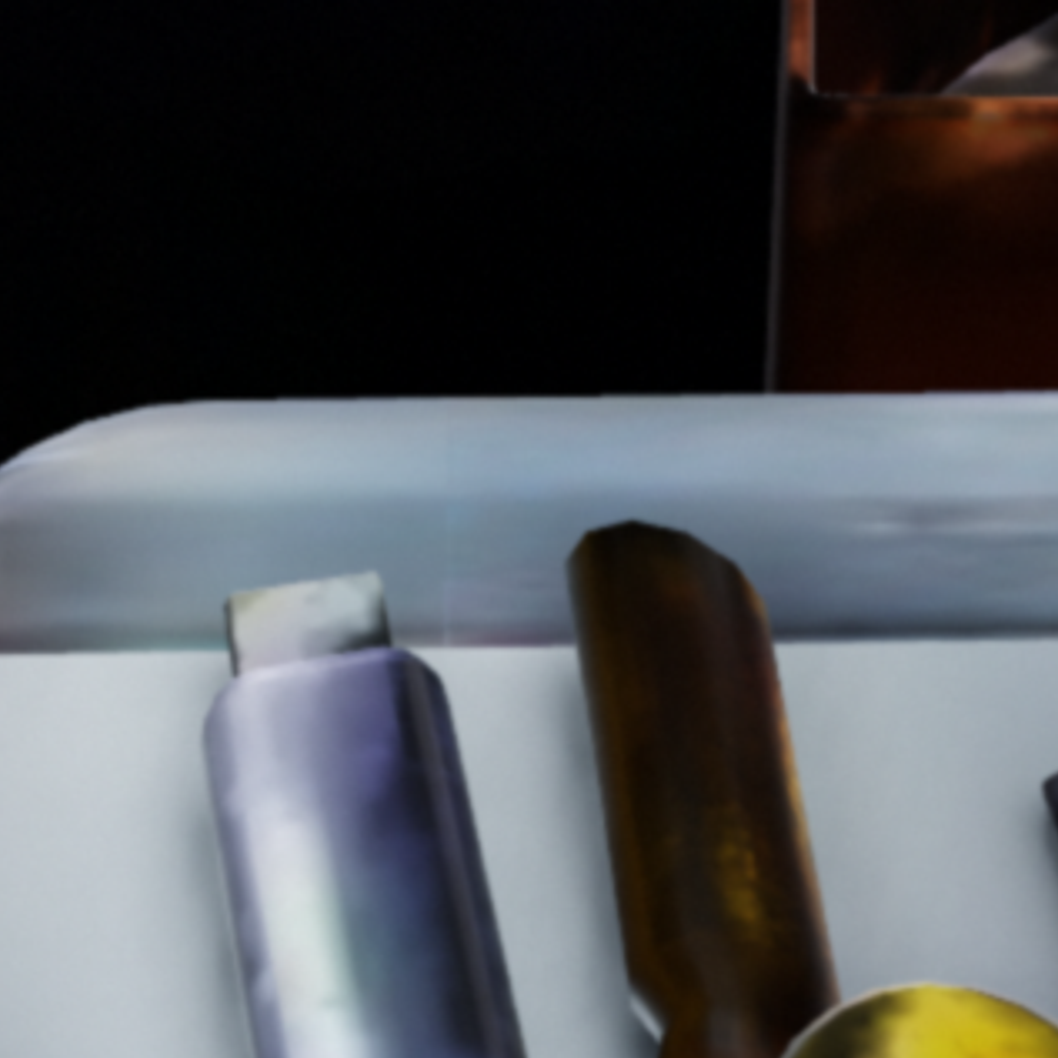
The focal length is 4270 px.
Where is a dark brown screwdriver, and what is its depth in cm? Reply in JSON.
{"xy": [689, 675], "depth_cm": 37.7}
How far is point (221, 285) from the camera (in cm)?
100.1
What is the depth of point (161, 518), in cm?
41.4
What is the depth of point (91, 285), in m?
1.010
